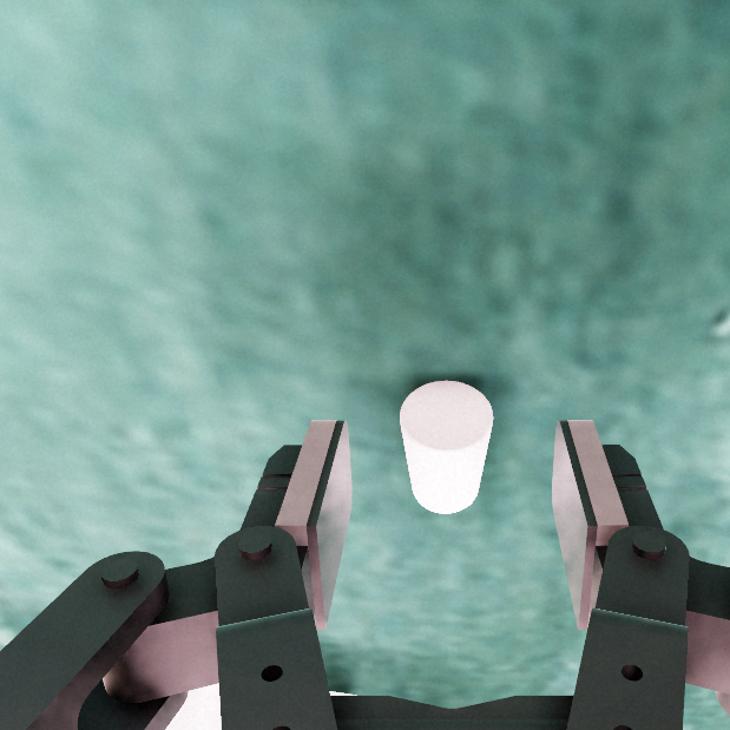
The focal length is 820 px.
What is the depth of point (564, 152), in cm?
14.5
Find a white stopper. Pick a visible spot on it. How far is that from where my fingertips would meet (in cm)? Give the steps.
Where the fingertips would meet: at (452, 472), depth ≈ 16.4 cm
White stopper: at (452, 415), depth ≈ 17.5 cm
Forward = object depth − fingertip depth = 17.5 − 16.4 = 1.1 cm
Right of the fingertips ≈ 0.0 cm
Down from the fingertips ≈ -1.1 cm
Distance = √(forward² + right² + down²) = √(1.1² + 0.0² + (-1.1)²) = 1.6 cm
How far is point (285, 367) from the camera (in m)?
0.180
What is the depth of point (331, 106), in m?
0.139
